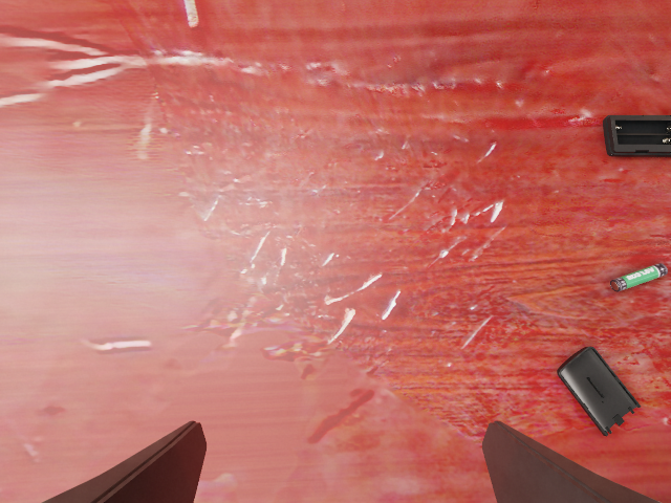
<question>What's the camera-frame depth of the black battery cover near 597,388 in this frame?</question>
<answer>Approx. 13.5 inches.</answer>
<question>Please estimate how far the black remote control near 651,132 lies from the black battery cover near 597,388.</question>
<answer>Approx. 8.8 inches.</answer>
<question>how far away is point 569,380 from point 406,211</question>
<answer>Approx. 7.1 inches.</answer>
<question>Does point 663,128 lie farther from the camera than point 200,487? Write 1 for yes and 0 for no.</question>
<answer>1</answer>
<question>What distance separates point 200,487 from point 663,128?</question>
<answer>Approx. 18.6 inches.</answer>
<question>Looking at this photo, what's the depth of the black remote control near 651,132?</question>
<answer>Approx. 15.3 inches.</answer>
